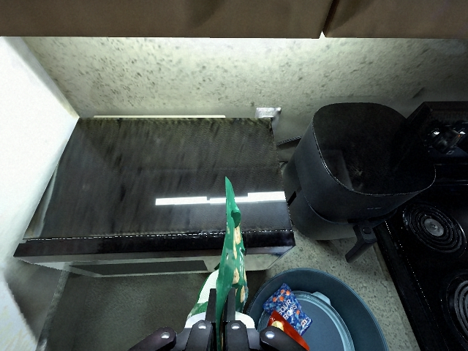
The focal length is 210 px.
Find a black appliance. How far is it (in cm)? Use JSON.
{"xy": [338, 168], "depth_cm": 45.7}
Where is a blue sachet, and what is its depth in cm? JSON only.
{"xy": [293, 308], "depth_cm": 51.7}
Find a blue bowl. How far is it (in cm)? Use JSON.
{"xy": [304, 277], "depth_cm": 53.2}
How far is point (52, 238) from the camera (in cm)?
37.3
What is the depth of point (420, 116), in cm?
51.9
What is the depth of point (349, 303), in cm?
50.2
